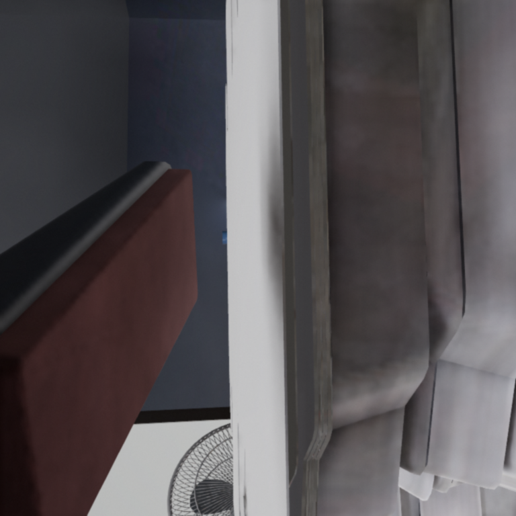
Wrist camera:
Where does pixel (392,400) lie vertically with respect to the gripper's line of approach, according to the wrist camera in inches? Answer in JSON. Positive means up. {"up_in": -1.6}
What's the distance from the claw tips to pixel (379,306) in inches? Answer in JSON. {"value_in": 1.2}
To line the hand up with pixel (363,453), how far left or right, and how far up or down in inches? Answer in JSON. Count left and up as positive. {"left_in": 0.0, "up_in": -2.2}
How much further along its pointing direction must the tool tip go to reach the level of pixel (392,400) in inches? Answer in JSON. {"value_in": 1.0}
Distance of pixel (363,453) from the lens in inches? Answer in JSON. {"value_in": 6.2}
